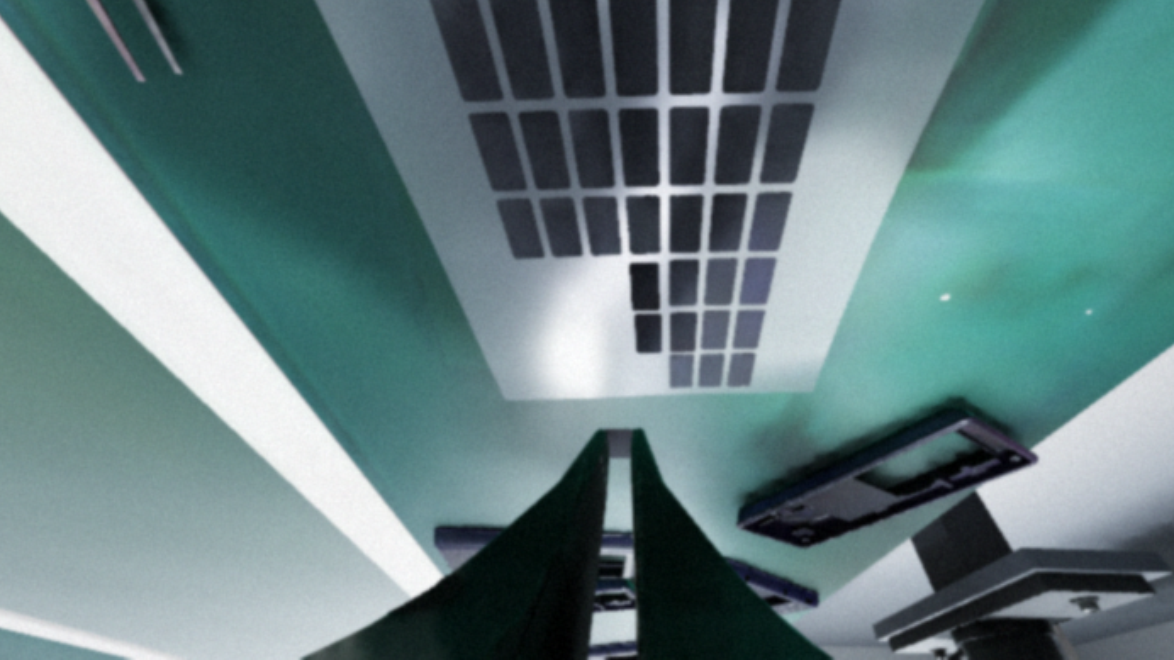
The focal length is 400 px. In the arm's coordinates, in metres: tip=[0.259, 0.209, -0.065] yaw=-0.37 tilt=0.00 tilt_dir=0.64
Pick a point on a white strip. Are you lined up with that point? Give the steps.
White strip: pixel (36, 194)
Going straight down, the gripper lands at: (621, 363)
Gap right in the image ≈ -0.142 m
Gap up in the image ≈ 0.064 m
Image right, in the arm's axes = (cos(yaw), sin(yaw)) = (cos(-0.37), sin(-0.37)) = (0.932, -0.362)
Image up, in the arm's axes = (-sin(yaw), cos(yaw)) = (0.362, 0.932)
Move = gap right × image right + gap up × image up = -0.142 × (0.932, -0.362) + 0.064 × (0.362, 0.932) = (-0.109, 0.111) m
Goal = tip + move = (0.259, 0.209) + (-0.109, 0.111) = (0.150, 0.320) m
Distance to move = √((-0.109)² + 0.111²) = 0.156 m
Lined up (within 0.02 m)? 0.156 ≥ 0.02, so no
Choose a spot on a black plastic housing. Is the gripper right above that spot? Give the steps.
Black plastic housing: pixel (811, 523)
Going straight down, the gripper lands at: (621, 363)
Gap right in the image ≈ 0.103 m
Gap up in the image ≈ -0.140 m
Image right, in the arm's axes = (cos(yaw), sin(yaw)) = (cos(-0.37), sin(-0.37)) = (0.932, -0.362)
Image up, in the arm's axes = (-sin(yaw), cos(yaw)) = (0.362, 0.932)
Move = gap right × image right + gap up × image up = 0.103 × (0.932, -0.362) + (-0.140) × (0.362, 0.932) = (0.045, -0.168) m
Goal = tip + move = (0.259, 0.209) + (0.045, -0.168) = (0.304, 0.041) m
Distance to move = √(0.045² + (-0.168)²) = 0.174 m
Lined up (within 0.02 m)? 0.174 ≥ 0.02, so no
